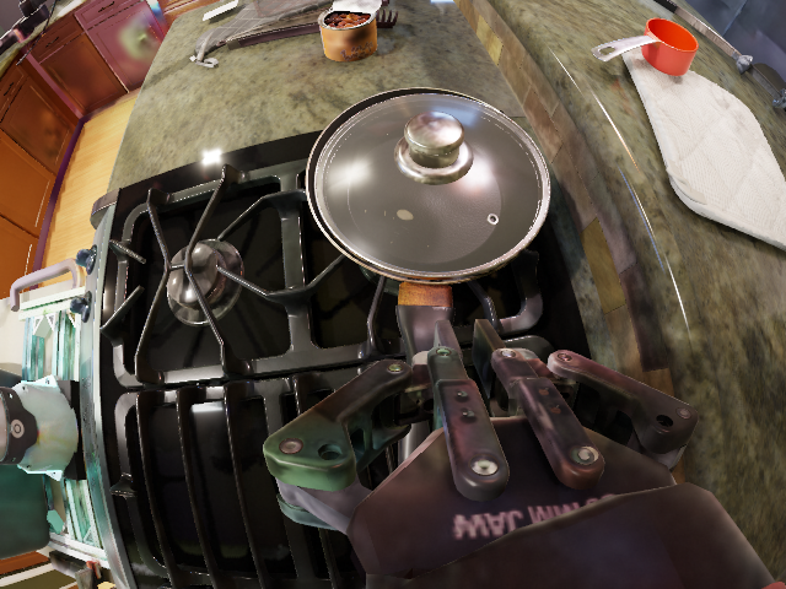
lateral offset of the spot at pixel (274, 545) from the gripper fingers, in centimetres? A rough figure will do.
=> 15 cm left
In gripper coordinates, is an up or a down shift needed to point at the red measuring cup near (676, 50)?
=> Up
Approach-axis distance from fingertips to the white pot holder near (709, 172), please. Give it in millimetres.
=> 45 mm
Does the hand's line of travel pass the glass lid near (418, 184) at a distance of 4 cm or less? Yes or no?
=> No
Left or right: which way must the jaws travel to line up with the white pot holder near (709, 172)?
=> Right
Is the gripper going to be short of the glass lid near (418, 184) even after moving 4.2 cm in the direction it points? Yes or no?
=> Yes
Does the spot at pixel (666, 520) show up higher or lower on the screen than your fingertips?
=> Lower
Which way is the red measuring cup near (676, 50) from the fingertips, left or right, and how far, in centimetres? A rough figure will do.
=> 21 cm right
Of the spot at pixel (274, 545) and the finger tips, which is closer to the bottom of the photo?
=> The spot at pixel (274, 545)
